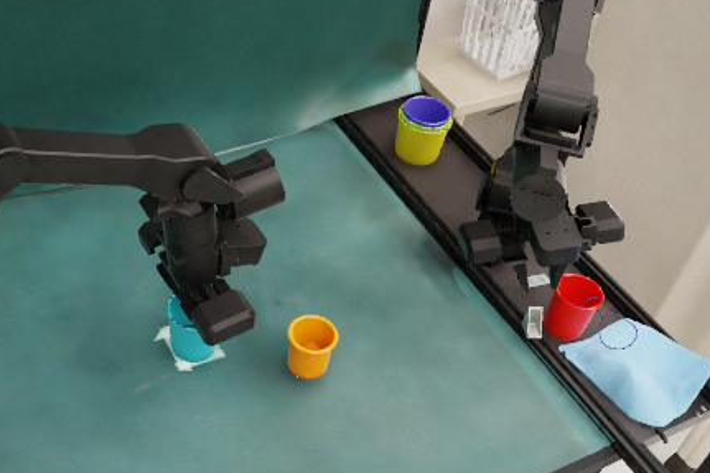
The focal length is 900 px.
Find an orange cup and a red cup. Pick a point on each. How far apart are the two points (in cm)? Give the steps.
Orange cup: at (313, 327), depth ~ 109.4 cm
Red cup: at (567, 305), depth ~ 114.1 cm
Offset in the image plane ~ 32.2 cm
Depth offset = 114.1 - 109.4 = 4.7 cm
Straight-line distance = sqrt(offset in the image plane**2 + depth offset**2) = sqrt(32.2**2 + 4.7**2) = 32.5 cm
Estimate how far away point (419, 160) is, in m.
1.415
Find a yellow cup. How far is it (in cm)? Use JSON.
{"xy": [412, 140], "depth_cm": 139.2}
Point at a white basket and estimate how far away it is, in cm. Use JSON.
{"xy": [483, 53], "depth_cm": 163.9}
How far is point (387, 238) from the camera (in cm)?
129.3
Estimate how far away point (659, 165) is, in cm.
148.1
